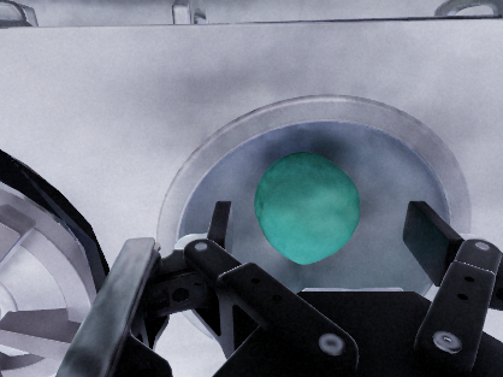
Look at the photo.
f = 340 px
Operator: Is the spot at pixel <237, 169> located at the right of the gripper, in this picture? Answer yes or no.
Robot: no
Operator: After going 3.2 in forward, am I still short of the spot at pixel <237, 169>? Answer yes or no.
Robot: no
